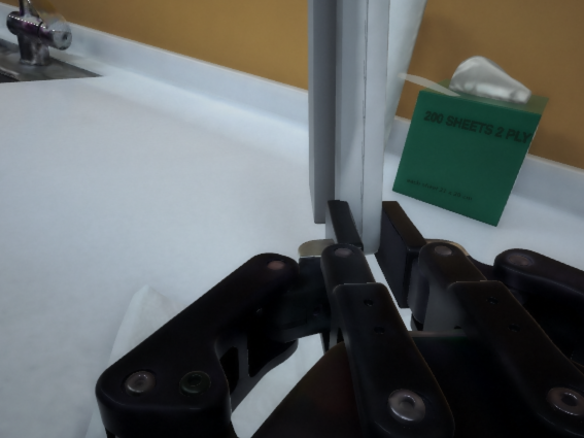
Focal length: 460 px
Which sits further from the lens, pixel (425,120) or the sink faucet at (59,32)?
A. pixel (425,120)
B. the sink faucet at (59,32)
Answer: B
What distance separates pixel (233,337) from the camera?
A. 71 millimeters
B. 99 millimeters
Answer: B
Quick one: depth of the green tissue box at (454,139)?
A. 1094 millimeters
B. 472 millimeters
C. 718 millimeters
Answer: B
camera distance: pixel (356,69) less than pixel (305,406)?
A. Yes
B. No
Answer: B
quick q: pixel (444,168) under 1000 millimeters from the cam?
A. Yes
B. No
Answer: A
